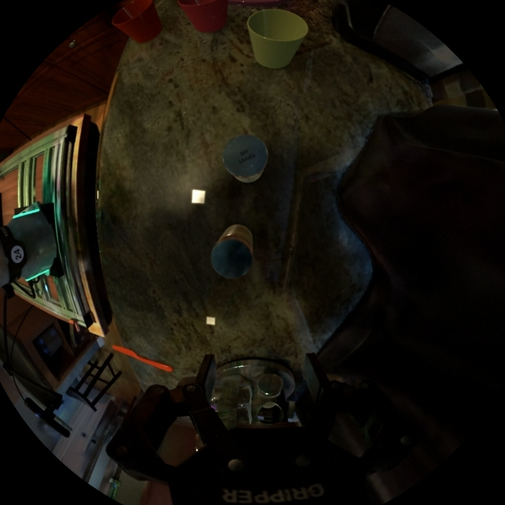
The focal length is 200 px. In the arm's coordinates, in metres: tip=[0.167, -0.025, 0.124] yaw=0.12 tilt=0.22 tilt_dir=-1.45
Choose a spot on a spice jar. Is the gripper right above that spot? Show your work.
Spice jar: at (237, 260)
Going straight down, the gripper lands at: (256, 275)
Error right in the picture ~ -0.022 m
Error up in the picture ~ 0.058 m
Picture right, in the arm's axes = (cos(yaw), sin(yaw)) = (cos(0.12), sin(0.12)) = (0.993, 0.120)
Picture up, in the arm's axes = (-sin(yaw), cos(yaw)) = (-0.120, 0.993)
Move = error right * picture right + error up * picture up = -0.022 * (0.993, 0.120) + 0.058 * (-0.120, 0.993) = (-0.029, 0.055) m
Target = tip + move = (0.167, -0.025) + (-0.029, 0.055) = (0.138, 0.030) m
Length of the move = sqrt((-0.029)**2 + 0.055**2) = 0.062 m
Lined up (within 0.02 m)? 0.062 >= 0.02, so no
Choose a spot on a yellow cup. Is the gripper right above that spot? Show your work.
Yellow cup: at (270, 37)
Going straight down, the gripper lands at: (256, 275)
Error right in the picture ~ 0.019 m
Error up in the picture ~ 0.391 m
Picture right, in the arm's axes = (cos(yaw), sin(yaw)) = (cos(0.12), sin(0.12)) = (0.993, 0.120)
Picture up, in the arm's axes = (-sin(yaw), cos(yaw)) = (-0.120, 0.993)
Move = error right * picture right + error up * picture up = 0.019 * (0.993, 0.120) + 0.391 * (-0.120, 0.993) = (-0.028, 0.391) m
Target = tip + move = (0.167, -0.025) + (-0.028, 0.391) = (0.139, 0.366) m
Length of the move = sqrt((-0.028)**2 + 0.391**2) = 0.392 m
Lined up (within 0.02 m)? 0.392 >= 0.02, so no
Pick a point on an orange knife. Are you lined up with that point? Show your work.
Orange knife: at (117, 348)
Going straight down, the gripper lands at: (256, 275)
Error right in the picture ~ -0.348 m
Error up in the picture ~ -0.217 m
Picture right, in the arm's axes = (cos(yaw), sin(yaw)) = (cos(0.12), sin(0.12)) = (0.993, 0.120)
Picture up, in the arm's axes = (-sin(yaw), cos(yaw)) = (-0.120, 0.993)
Move = error right * picture right + error up * picture up = -0.348 * (0.993, 0.120) + (-0.217) * (-0.120, 0.993) = (-0.320, -0.257) m
Target = tip + move = (0.167, -0.025) + (-0.320, -0.257) = (-0.153, -0.282) m
Length of the move = sqrt((-0.320)**2 + (-0.257)**2) = 0.410 m
Lined up (within 0.02 m)? 0.410 >= 0.02, so no
